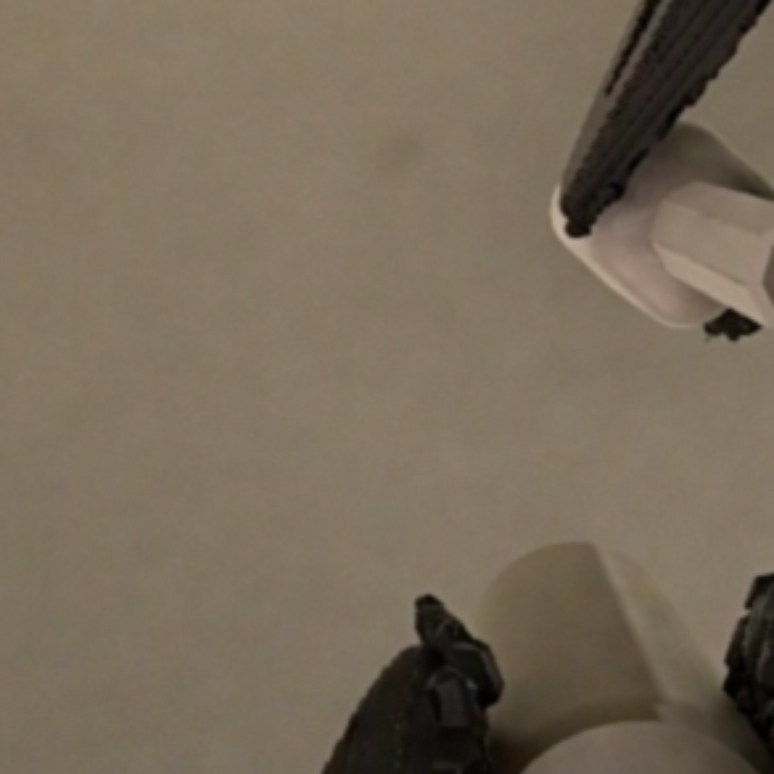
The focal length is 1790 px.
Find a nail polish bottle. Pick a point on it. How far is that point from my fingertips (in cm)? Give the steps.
Where the fingertips would meet: at (614, 704), depth ≈ 9.4 cm
Nail polish bottle: at (762, 254), depth ≈ 16.4 cm
Forward = object depth − fingertip depth = 16.4 − 9.4 = 7.0 cm
Right of the fingertips ≈ 1.8 cm
Down from the fingertips ≈ -2.9 cm
Distance = √(forward² + right² + down²) = √(7.0² + 1.8² + (-2.9)²) = 7.8 cm
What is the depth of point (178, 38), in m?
0.301
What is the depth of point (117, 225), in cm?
29.9
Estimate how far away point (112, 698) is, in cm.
30.0
